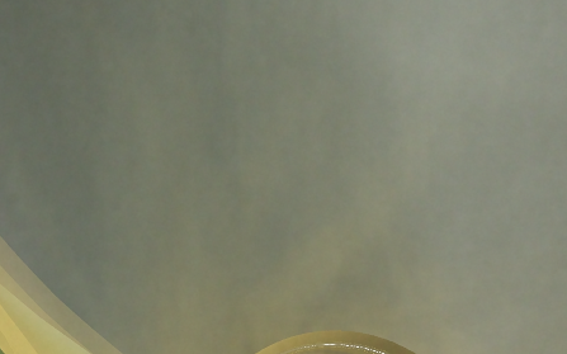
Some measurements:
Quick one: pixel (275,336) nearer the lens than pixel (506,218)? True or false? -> False.
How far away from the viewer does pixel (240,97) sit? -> The camera is 8.7 centimeters from pixel (240,97).
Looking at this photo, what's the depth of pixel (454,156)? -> The camera is 10.0 centimeters from pixel (454,156).
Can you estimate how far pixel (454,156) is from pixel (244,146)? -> About 2.9 centimeters apart.
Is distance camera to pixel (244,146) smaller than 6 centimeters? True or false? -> False.
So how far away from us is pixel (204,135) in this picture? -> Somewhere near 8.8 centimeters.
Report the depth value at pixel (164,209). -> 9.0 centimeters.
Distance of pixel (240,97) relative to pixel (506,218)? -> About 4.3 centimeters.
